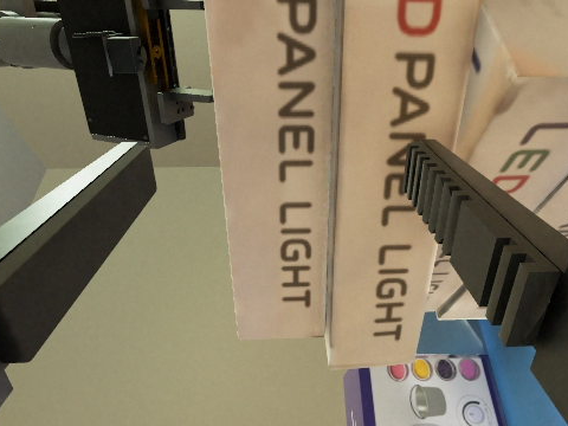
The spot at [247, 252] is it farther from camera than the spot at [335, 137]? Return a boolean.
true

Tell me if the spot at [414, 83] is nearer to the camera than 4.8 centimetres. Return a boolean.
false

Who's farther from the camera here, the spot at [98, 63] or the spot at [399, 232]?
The farther one is the spot at [98, 63].

